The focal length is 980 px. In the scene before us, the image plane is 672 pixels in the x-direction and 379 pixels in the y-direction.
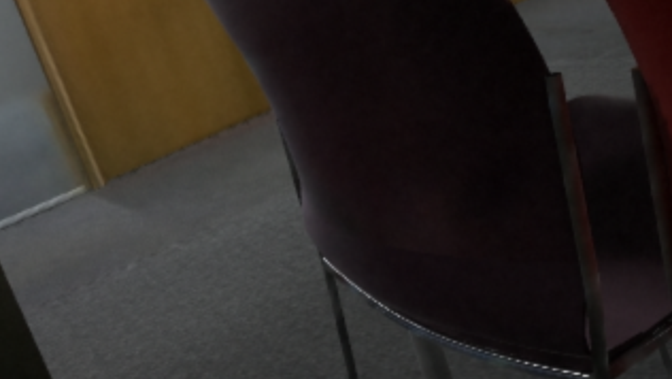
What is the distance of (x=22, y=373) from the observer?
735mm

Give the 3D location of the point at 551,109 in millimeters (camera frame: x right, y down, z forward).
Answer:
(140, -52, 648)

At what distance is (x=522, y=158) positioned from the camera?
0.69m

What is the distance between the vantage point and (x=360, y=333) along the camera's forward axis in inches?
75.52

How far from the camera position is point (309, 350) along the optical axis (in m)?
1.92

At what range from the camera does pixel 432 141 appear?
72.1 cm

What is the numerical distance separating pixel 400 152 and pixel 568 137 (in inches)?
5.59

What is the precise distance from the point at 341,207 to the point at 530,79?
0.837 ft

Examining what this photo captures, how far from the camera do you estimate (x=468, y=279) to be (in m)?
0.76

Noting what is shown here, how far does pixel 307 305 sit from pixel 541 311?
144.1 cm

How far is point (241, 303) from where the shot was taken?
2266 millimetres

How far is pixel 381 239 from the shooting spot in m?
0.82

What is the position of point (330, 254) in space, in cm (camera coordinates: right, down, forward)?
(-0.6, 6.5, 97.2)

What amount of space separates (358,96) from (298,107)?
8.9 centimetres
